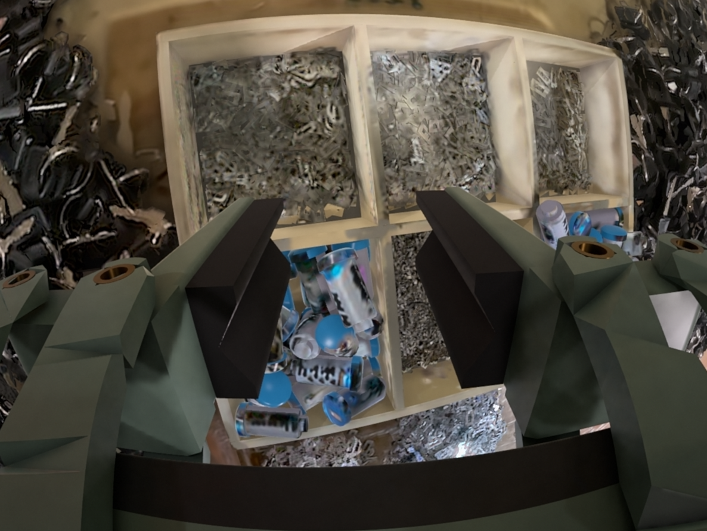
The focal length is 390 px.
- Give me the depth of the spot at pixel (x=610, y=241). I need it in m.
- 0.185 m, roughly.
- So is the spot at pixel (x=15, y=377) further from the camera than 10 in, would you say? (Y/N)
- N.
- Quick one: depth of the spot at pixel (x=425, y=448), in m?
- 0.234 m or so.
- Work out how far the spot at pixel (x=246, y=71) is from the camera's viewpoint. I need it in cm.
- Estimated at 16.0 cm.
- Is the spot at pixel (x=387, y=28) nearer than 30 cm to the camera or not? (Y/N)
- Y.
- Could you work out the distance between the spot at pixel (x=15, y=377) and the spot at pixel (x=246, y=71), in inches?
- Estimated: 7.4 in.
